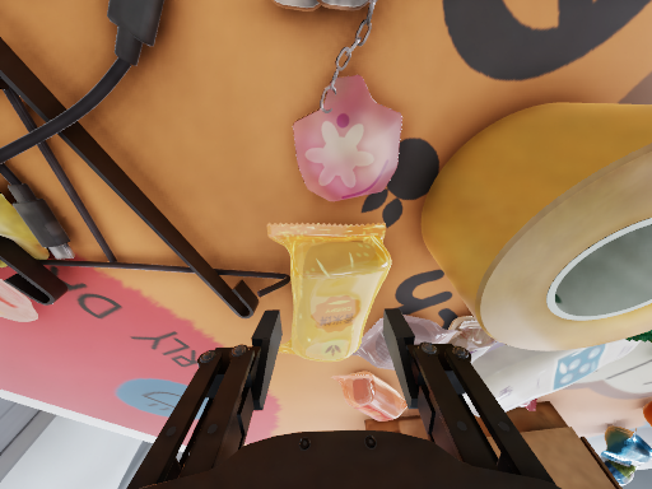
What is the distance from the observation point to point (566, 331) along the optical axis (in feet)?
0.240

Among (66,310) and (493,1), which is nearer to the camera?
(493,1)

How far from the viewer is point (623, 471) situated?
322 mm

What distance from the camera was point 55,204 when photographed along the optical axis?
97mm

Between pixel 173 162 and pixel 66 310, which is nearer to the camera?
pixel 173 162

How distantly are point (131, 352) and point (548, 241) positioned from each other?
242 millimetres

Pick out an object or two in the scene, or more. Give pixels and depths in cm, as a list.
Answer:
- orange red wrapped candy [368,403]: 16.2 cm
- blue snack packet [616,447]: 24.5 cm
- yellow rice cracker pack [340,304]: 10.1 cm
- pink keychain charm [367,129]: 7.8 cm

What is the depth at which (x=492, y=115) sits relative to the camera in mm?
79

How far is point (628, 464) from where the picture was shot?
25.5cm

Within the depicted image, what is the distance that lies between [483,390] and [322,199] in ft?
0.278

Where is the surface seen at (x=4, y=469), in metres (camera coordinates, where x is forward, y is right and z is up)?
(0.878, -1.295, -0.905)

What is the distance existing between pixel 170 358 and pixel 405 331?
7.10 inches

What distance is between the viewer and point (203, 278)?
10.1 cm

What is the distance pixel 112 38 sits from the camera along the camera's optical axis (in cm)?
6.7

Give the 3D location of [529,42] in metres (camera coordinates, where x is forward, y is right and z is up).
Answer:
(0.068, 0.063, 0.063)

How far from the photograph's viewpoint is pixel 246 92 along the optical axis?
7.4 centimetres

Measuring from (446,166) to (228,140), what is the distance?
0.085 m

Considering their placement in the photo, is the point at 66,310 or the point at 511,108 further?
the point at 66,310
